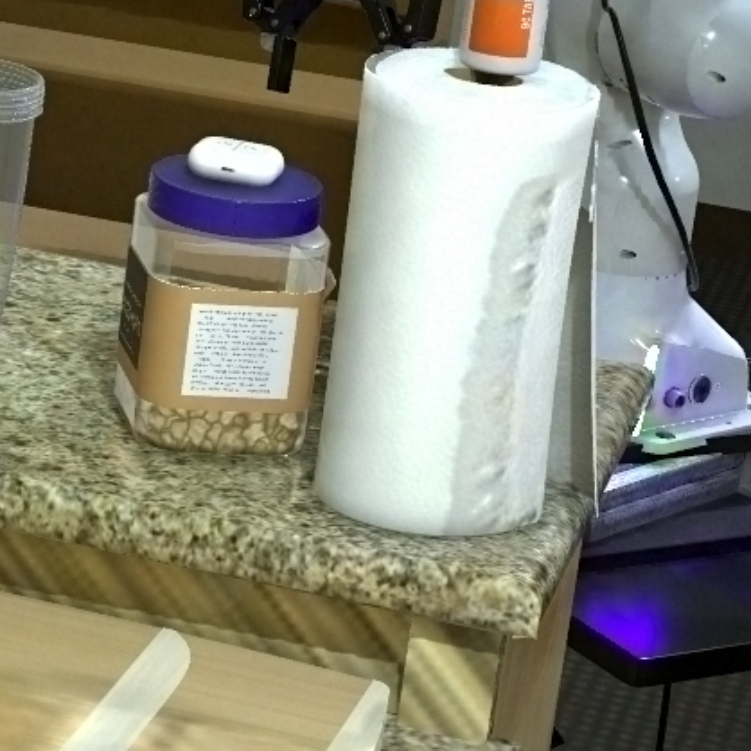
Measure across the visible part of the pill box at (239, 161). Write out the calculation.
Actual size ≈ 6.3 cm
Endpoints: (188, 152), (283, 170)
Size in the image = sqrt((283 - 188)^2 + (170 - 152)^2) = 97 px
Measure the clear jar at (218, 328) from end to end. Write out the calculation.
Actual size ≈ 14.7 cm
Endpoints: (202, 454), (231, 237)
Size in the image = sqrt((231 - 202)^2 + (454 - 237)^2) = 219 px
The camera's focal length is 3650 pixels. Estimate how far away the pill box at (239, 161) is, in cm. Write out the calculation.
Depth = focal length * actual size / size in the image = 3650 * 6.3 / 97 = 237.1 cm
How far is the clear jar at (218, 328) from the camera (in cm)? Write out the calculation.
Depth = focal length * actual size / size in the image = 3650 * 14.7 / 219 = 245.0 cm
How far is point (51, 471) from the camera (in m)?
2.315
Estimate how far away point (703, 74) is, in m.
2.830
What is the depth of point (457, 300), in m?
2.227
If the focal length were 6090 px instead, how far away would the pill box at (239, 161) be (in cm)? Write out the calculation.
Depth = focal length * actual size / size in the image = 6090 * 6.3 / 97 = 395.5 cm
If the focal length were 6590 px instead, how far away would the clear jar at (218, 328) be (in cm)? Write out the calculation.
Depth = focal length * actual size / size in the image = 6590 * 14.7 / 219 = 442.3 cm
